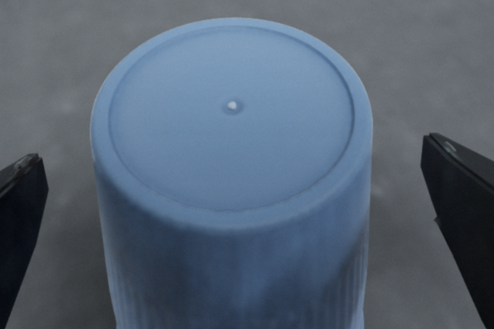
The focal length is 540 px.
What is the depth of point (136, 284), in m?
0.113
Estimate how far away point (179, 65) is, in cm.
11.9
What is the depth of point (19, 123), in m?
0.298
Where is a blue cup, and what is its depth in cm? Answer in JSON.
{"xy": [233, 159], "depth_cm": 10.1}
